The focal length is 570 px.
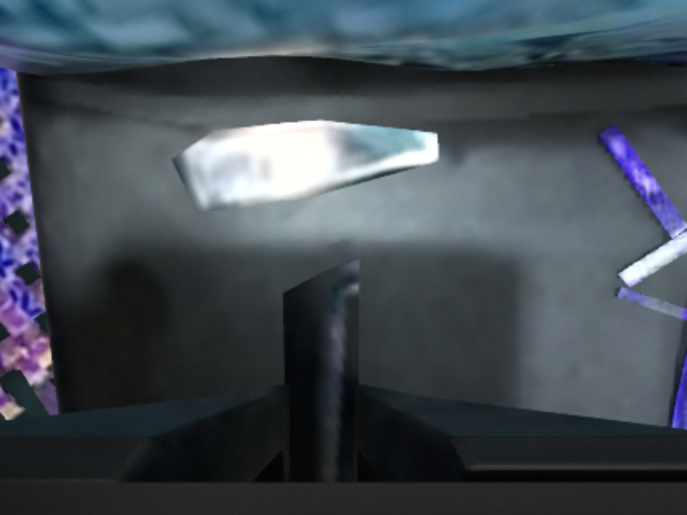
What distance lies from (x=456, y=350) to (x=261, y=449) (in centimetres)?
8.2

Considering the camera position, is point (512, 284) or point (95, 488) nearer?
point (95, 488)

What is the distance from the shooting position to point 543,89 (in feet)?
0.441

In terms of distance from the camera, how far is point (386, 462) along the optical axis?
62mm

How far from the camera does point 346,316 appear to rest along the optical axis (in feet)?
0.342

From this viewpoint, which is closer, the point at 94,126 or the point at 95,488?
the point at 95,488

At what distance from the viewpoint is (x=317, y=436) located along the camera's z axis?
10.9 cm

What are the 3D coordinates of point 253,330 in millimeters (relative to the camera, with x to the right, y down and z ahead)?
(-23, 18, 142)

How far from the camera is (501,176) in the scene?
0.138 m

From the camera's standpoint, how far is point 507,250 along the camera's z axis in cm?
14.1

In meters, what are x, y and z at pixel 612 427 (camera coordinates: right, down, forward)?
(0.019, 0.012, 0.042)

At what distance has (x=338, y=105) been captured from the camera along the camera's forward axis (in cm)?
13.3

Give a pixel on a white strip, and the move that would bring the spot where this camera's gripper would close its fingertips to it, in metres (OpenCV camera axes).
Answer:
(652,263), offset (0.079, -0.030, 0.030)

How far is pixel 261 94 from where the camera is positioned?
132 mm

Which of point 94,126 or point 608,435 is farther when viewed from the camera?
point 94,126

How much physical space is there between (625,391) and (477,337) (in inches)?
1.65

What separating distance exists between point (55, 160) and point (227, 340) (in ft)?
0.194

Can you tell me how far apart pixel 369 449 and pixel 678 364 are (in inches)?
4.27
